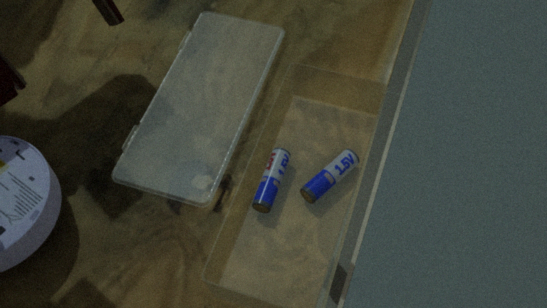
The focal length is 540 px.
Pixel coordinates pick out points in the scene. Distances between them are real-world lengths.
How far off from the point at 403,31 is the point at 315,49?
0.080 m

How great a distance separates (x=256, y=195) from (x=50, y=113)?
19.3 cm

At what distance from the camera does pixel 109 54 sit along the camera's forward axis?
0.474 metres

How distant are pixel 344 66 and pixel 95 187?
223mm

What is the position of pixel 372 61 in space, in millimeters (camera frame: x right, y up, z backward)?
(84, 78, -458)

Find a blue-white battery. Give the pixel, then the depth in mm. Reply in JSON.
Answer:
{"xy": [326, 182], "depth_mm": 381}

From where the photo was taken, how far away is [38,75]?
0.463m

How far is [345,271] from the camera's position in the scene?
3.558 ft

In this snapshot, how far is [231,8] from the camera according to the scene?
0.499m

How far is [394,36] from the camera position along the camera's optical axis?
1.551 ft

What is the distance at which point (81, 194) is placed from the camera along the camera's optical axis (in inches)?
15.77

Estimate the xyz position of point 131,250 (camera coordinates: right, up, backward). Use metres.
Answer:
(-0.099, -0.067, -0.375)

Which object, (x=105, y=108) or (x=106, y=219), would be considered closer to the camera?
(x=106, y=219)

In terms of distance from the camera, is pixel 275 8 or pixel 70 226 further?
pixel 275 8

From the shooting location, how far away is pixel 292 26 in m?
0.484

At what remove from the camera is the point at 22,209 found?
35.1 cm

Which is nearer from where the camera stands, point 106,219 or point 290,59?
point 106,219

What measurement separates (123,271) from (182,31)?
22.6 centimetres
